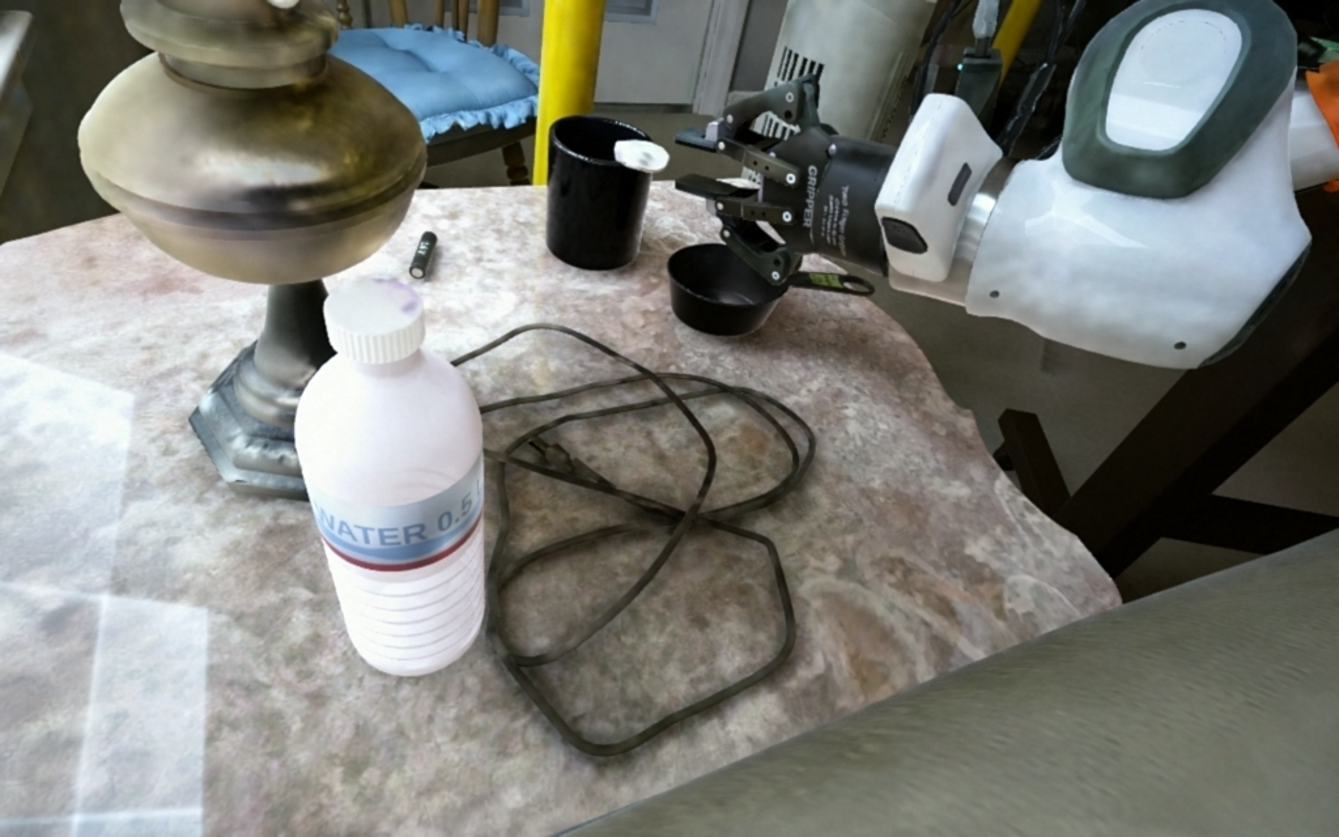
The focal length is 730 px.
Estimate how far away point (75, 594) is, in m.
0.34
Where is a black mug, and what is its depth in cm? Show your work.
Location: (595, 195)
Endpoints: (591, 270), (602, 117)
Size in the image = sqrt((602 - 591)**2 + (270 - 117)**2) = 153 px
Real size ~ 12.2 cm
Depth = focal length * real size / size in the image = 730 * 12.2 / 153 = 58.2 cm
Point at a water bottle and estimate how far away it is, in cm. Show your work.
Location: (389, 521)
Endpoints: (315, 514), (483, 509)
Size in the image = sqrt((483 - 315)**2 + (514 - 509)**2) = 168 px
Real size ~ 6.0 cm
Depth = focal length * real size / size in the image = 730 * 6.0 / 168 = 26.1 cm
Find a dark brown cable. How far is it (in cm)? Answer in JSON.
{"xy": [556, 450], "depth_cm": 43.8}
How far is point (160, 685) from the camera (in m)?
0.32
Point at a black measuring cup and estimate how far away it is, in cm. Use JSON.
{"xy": [743, 294], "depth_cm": 60.1}
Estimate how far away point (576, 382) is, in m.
0.50
